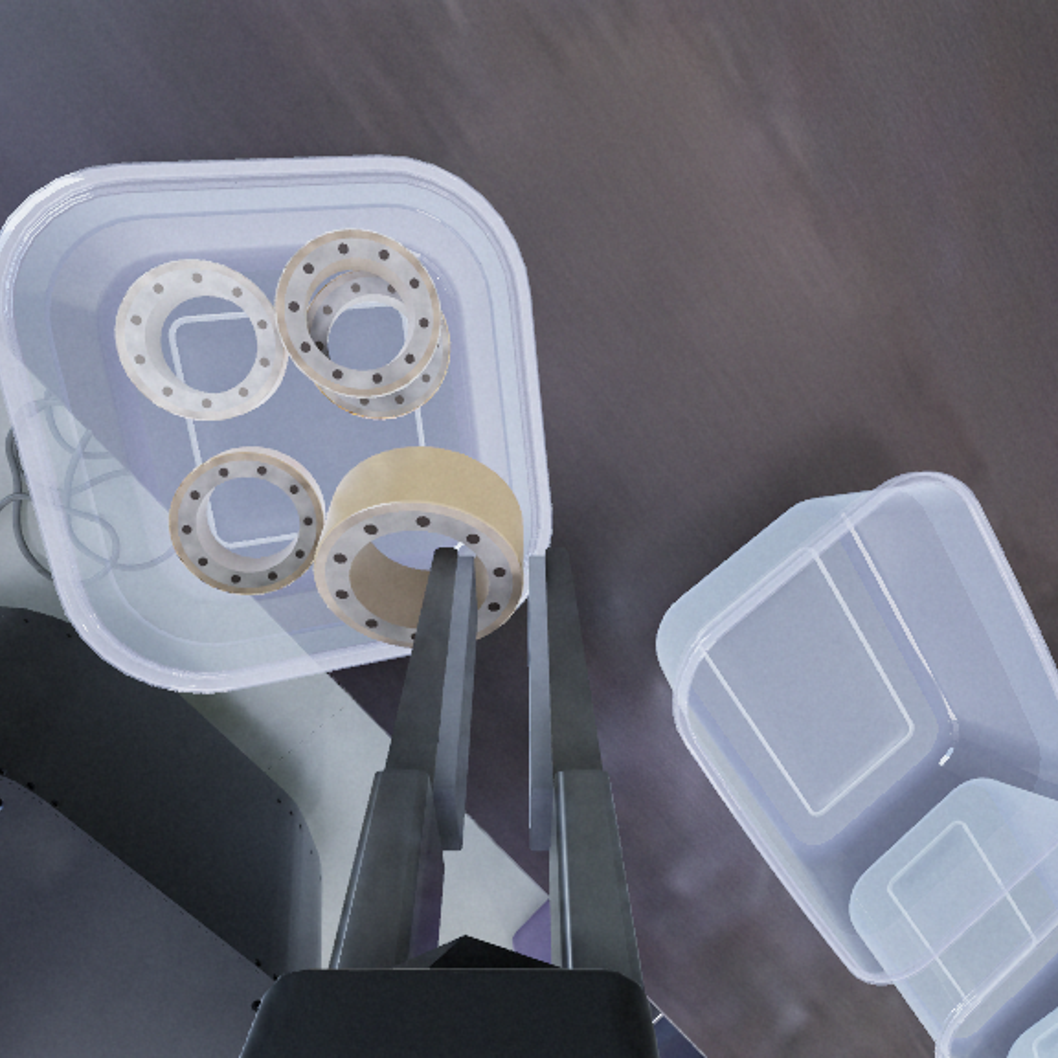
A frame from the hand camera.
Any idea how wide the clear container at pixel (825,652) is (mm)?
125 millimetres
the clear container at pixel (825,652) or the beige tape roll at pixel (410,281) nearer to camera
The beige tape roll
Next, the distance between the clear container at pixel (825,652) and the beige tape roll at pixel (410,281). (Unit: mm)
214 millimetres
